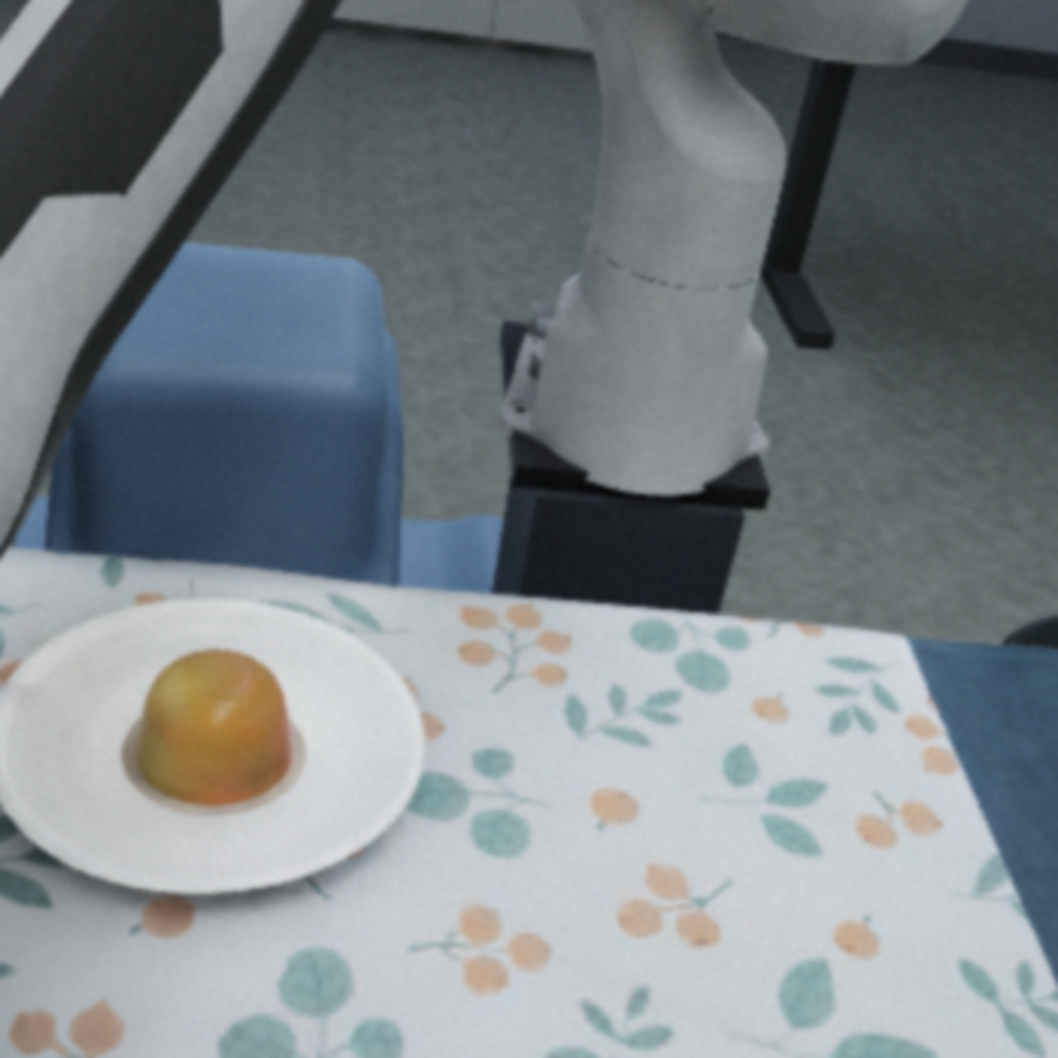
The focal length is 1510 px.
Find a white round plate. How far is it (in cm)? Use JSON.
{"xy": [89, 810], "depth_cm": 68.6}
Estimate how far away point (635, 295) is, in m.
0.917
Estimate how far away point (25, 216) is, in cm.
34.0
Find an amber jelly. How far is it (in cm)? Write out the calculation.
Location: (222, 713)
Edges: (128, 732), (299, 732)
Span in the image = 299 - 128 = 171 px
True span ~ 8.2 cm
Depth = focal length * true span / span in the image = 1510 * 8.2 / 171 = 72.4 cm
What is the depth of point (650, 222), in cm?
88.9
